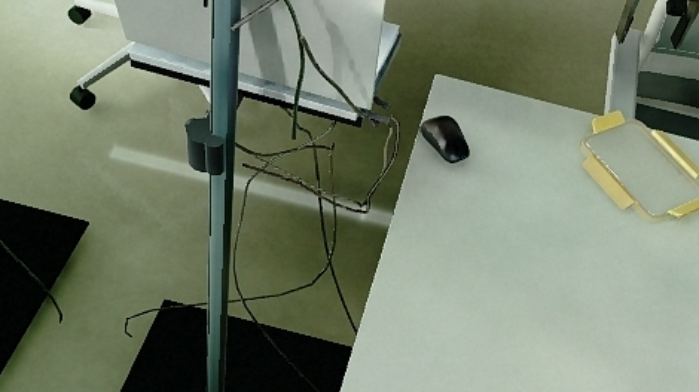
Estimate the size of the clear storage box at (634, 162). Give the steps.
Real span ≈ 22.5 cm
Edge pixels: (593, 121), (687, 215)
Apparent span = √((687 − 593)² + (215 − 121)²) = 133 px
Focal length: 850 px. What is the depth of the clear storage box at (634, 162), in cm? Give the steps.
Distance from the camera = focal length × real span / apparent span = 850 × 22.5 / 133 = 143.8 cm
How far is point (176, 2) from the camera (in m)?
1.075
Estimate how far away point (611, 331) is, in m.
1.200
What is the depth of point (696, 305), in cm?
125.2
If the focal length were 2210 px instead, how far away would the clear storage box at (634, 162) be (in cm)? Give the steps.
Distance from the camera = focal length × real span / apparent span = 2210 × 22.5 / 133 = 373.9 cm
